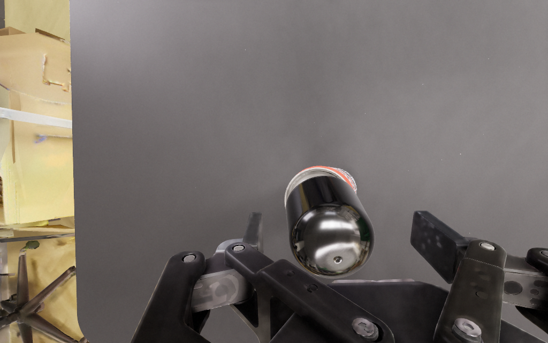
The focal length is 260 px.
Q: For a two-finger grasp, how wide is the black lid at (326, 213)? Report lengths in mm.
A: 49 mm
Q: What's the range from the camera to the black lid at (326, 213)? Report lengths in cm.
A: 14.6 cm
